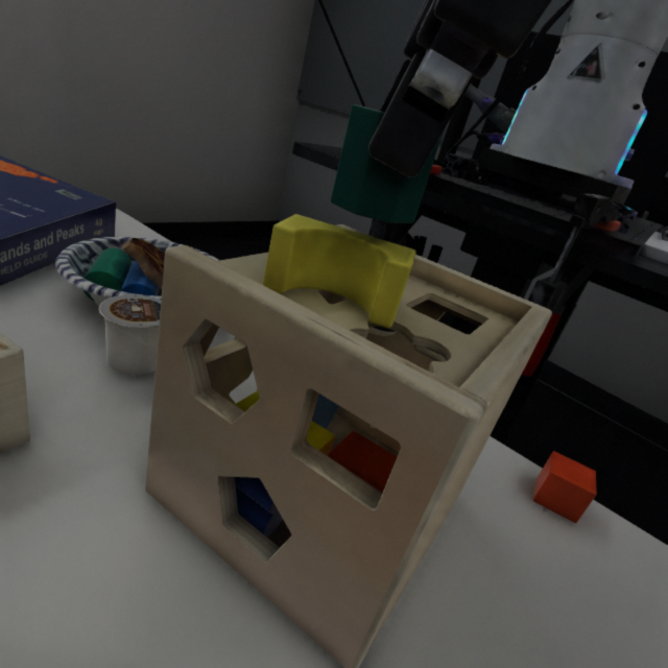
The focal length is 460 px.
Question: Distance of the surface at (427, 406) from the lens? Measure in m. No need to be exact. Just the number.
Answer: 0.14

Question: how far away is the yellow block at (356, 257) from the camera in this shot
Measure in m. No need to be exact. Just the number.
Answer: 0.21

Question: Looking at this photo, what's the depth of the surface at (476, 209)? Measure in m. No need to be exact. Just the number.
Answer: 0.49

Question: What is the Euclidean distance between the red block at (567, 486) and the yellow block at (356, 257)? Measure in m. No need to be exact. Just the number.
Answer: 0.22

